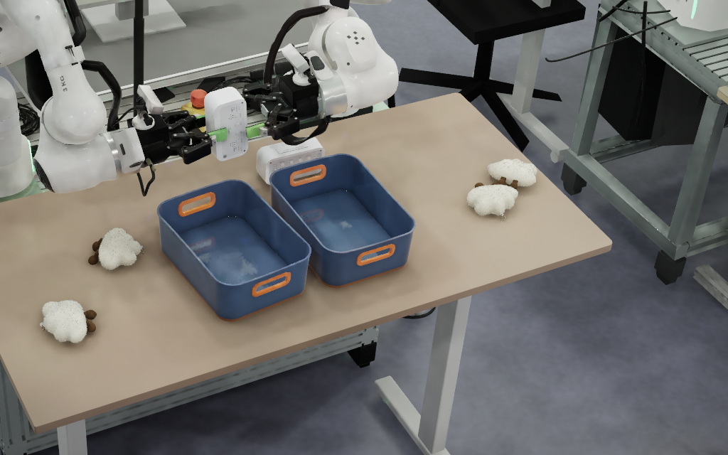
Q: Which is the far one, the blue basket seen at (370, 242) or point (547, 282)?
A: point (547, 282)
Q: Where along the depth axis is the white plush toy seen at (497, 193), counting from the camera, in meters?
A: around 2.73 m
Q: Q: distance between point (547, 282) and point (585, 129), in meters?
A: around 0.52 m
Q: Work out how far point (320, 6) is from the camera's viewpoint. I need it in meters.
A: around 2.72 m
